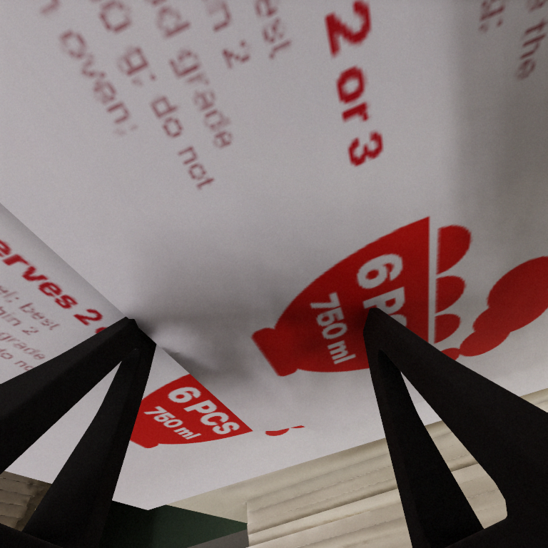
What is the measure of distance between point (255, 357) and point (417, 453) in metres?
0.061

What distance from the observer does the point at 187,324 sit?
9.0cm

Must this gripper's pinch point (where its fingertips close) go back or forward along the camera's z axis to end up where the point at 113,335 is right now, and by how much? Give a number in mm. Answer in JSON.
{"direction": "back", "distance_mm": 25}

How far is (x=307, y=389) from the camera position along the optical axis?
12.8cm

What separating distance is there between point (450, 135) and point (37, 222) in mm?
103

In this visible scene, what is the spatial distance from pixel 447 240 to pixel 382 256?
0.021 meters

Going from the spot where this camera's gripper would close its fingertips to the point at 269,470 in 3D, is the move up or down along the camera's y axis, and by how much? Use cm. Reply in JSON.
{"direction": "down", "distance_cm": 14.6}

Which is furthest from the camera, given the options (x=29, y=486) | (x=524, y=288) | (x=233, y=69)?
(x=29, y=486)

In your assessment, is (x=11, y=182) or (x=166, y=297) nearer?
(x=11, y=182)

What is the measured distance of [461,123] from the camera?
0.063m

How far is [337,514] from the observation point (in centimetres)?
27.8

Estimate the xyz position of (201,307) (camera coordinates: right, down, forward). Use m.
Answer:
(-0.024, 0.011, 0.086)

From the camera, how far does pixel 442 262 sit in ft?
0.296

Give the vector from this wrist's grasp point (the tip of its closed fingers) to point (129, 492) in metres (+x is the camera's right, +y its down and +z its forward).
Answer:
(-0.107, 0.152, 0.102)

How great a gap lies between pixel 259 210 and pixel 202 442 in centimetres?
16.6

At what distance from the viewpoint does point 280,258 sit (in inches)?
3.13

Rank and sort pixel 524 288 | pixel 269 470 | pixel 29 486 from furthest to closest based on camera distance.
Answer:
pixel 29 486, pixel 269 470, pixel 524 288

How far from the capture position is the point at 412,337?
7.4cm

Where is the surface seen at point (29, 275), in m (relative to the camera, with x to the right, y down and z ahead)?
(-0.077, 0.000, 0.082)

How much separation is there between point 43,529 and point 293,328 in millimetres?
86

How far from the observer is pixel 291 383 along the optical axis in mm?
122

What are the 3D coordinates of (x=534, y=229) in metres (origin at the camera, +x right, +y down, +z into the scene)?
(0.087, -0.015, 0.087)

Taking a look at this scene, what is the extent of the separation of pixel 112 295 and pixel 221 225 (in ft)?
0.132

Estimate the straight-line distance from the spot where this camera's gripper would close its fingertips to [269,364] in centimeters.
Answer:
2.4

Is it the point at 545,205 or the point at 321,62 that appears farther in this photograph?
the point at 545,205

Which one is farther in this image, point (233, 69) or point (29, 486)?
point (29, 486)

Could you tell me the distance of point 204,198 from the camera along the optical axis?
0.065 meters
